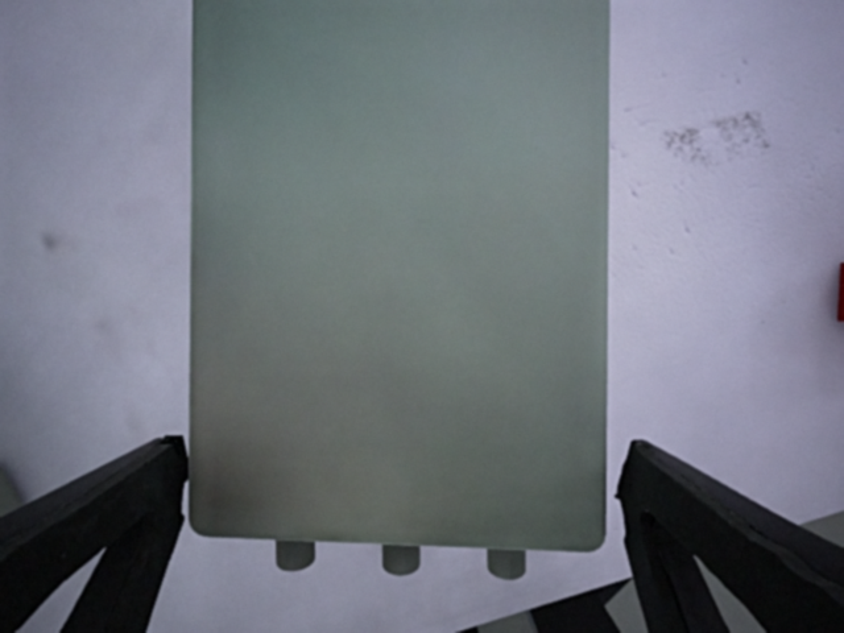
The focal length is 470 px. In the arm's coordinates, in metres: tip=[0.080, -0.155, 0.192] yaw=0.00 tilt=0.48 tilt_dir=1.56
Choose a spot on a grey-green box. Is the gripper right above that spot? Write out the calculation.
Grey-green box: pixel (368, 330)
Where the gripper would land: (409, 367)
Offset right in the image ≈ -0.007 m
Offset up in the image ≈ 0.028 m
Image right, in the arm's axes = (cos(yaw), sin(yaw)) = (cos(0.00), sin(0.00)) = (1.000, 0.000)
Image up, in the arm's axes = (-sin(yaw), cos(yaw)) = (0.000, 1.000)
Move = offset right × image right + offset up × image up = -0.007 × (1.000, 0.000) + 0.028 × (0.000, 1.000) = (-0.007, 0.028) m
Goal = tip + move = (0.080, -0.155) + (-0.007, 0.028) = (0.073, -0.127) m
Distance to move = √((-0.007)² + 0.028²) = 0.029 m
Lined up (within 0.02 m)? 0.029 ≥ 0.02, so no
